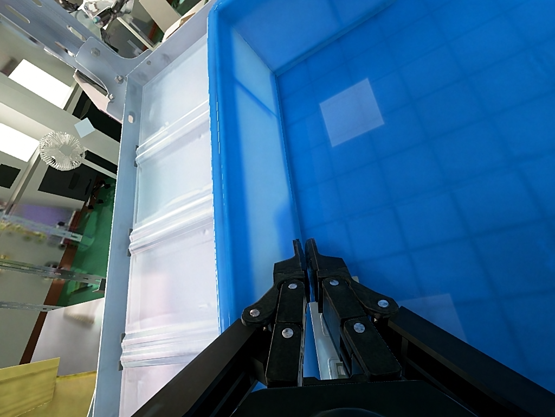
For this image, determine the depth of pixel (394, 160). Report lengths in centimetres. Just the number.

17.5

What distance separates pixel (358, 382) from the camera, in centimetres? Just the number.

7.3

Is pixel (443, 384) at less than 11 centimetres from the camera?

Yep.

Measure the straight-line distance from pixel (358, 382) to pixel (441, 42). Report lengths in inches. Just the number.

8.2

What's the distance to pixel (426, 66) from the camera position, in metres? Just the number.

0.181

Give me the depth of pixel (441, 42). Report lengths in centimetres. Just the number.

18.0

